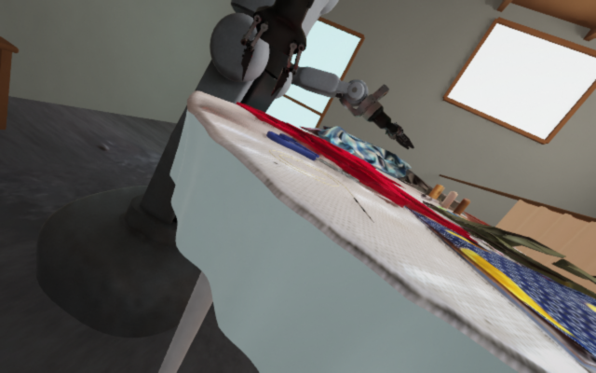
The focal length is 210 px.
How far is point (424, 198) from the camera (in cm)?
59.3
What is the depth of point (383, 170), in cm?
85.1
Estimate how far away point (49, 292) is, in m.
0.600
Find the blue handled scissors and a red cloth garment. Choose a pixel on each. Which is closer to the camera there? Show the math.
Blue handled scissors: at (297, 146), depth ~ 24.5 cm
Red cloth garment: at (398, 196), depth ~ 27.2 cm
Compare the depths: 24.5 < 27.2
Answer: blue handled scissors
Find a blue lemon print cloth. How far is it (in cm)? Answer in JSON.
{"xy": [528, 287], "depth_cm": 16.5}
